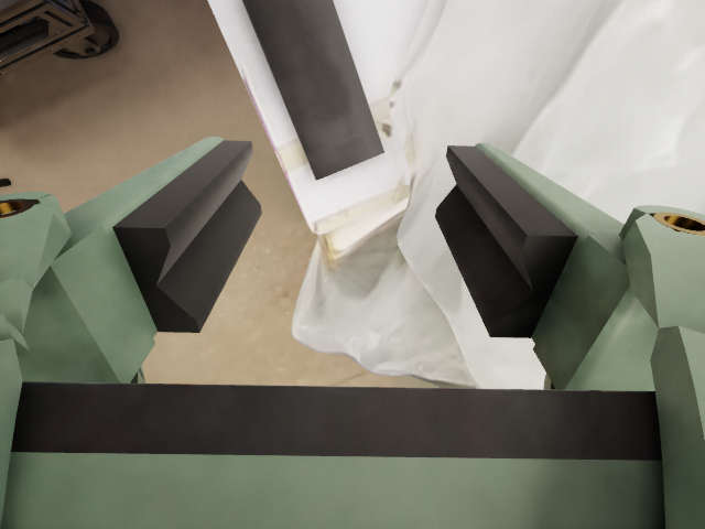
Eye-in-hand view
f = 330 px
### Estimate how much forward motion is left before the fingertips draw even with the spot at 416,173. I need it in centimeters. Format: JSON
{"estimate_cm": 6.2}

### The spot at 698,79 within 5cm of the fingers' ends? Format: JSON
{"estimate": false}

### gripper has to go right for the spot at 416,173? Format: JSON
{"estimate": true}

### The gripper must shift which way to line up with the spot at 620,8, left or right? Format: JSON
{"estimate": "right"}

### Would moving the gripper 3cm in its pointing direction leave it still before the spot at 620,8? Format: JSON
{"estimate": false}

